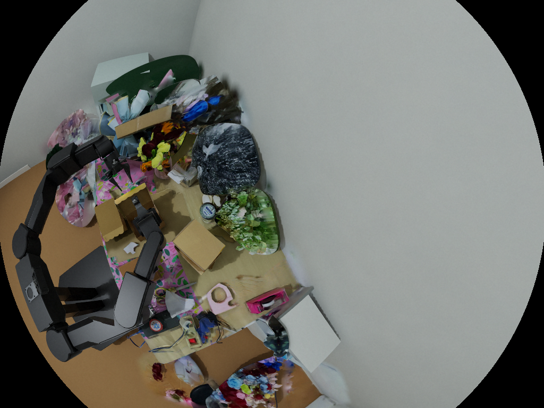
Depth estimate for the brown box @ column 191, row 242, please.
Approx. 576 millimeters

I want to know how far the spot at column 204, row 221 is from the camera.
Approx. 809 millimeters

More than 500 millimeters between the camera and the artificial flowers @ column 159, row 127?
Yes

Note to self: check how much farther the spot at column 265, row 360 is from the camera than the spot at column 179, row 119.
Approx. 335 millimeters

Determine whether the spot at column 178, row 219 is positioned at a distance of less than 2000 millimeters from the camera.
Yes

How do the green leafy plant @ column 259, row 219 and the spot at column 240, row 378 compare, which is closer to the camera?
The green leafy plant @ column 259, row 219

